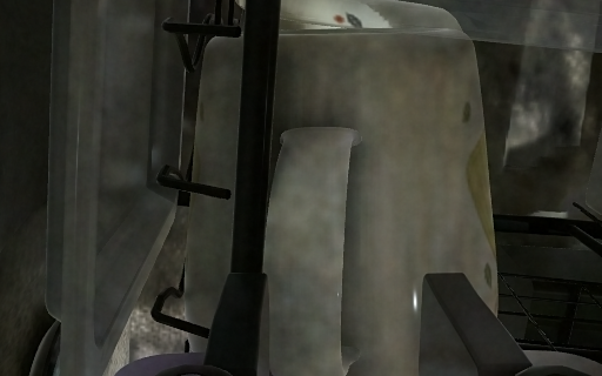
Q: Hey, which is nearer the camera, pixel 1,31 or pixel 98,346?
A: pixel 98,346
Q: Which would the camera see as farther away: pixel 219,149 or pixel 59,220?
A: pixel 219,149
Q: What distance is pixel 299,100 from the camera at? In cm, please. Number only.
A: 17.3
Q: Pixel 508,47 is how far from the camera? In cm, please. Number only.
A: 42.1
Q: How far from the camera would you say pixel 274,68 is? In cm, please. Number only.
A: 14.7
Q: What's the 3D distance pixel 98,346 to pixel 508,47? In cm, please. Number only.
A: 34.0
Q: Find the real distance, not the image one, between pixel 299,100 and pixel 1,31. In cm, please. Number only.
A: 9.3
